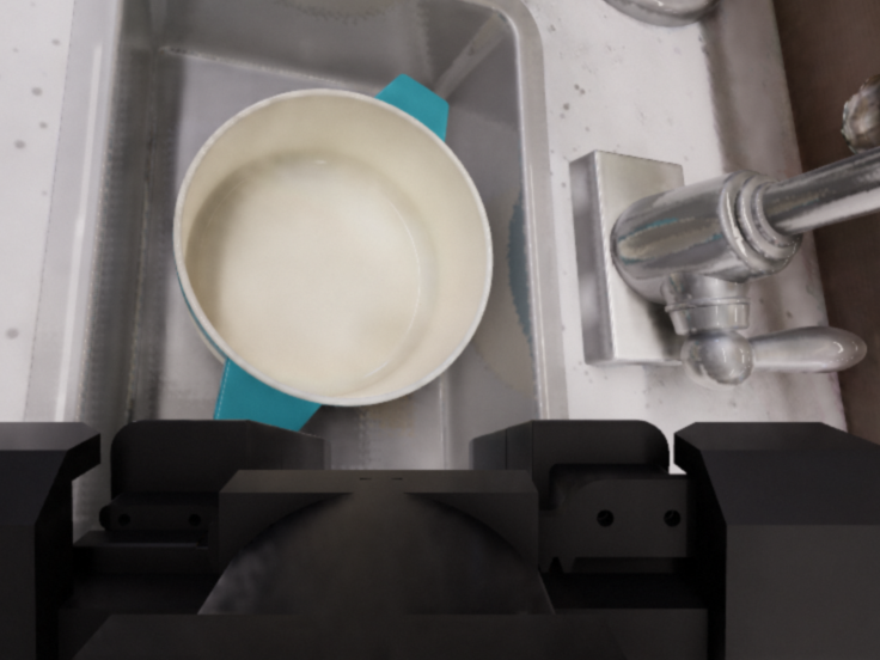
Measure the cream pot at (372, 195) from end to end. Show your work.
True span ≈ 12.6 cm
Edge pixels: (293, 90), (371, 404)
Apparent span = √((371 - 293)² + (404 - 90)²) = 324 px
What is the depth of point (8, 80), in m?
0.19
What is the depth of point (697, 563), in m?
0.10
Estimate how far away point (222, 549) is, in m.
0.09
